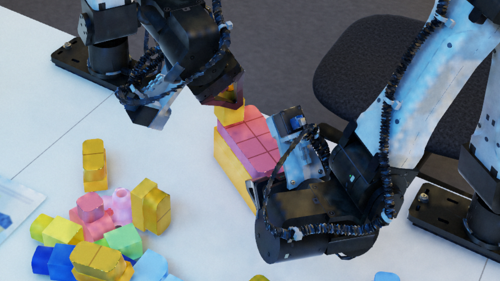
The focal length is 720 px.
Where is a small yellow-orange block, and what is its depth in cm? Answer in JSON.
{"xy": [93, 175], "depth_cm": 95.7}
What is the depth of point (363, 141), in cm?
73.2
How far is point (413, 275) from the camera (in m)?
0.885
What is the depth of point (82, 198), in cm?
88.5
